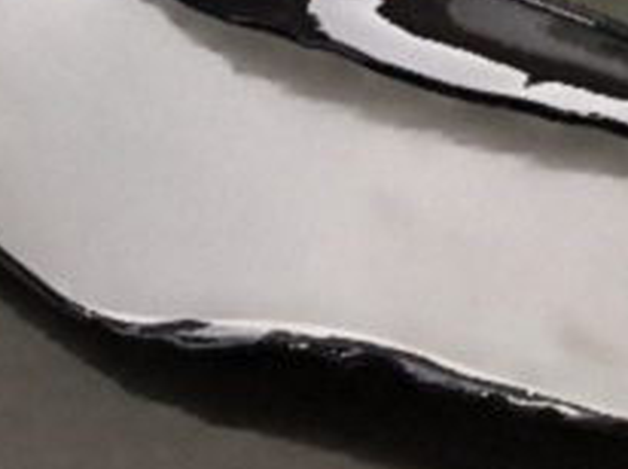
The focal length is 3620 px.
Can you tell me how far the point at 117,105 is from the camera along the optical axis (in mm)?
724

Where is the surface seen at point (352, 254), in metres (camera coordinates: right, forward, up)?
(0.008, 0.716, -0.004)

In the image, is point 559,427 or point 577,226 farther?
point 559,427

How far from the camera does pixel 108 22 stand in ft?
2.356

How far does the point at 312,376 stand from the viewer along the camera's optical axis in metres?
0.754

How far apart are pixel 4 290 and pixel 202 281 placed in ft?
0.195

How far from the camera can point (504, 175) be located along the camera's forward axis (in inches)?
27.15

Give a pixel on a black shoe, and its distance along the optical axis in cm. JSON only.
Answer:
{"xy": [199, 38], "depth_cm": 71.3}

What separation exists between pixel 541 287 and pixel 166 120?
85mm

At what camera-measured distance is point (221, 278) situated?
73.0 cm

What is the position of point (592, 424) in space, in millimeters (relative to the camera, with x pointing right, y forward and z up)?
(53, 685, -36)

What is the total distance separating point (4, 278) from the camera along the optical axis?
77.5cm

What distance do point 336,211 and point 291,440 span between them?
5.5 cm

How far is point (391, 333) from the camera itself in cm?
71.7

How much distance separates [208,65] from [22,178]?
5.2 centimetres

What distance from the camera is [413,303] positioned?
712 mm
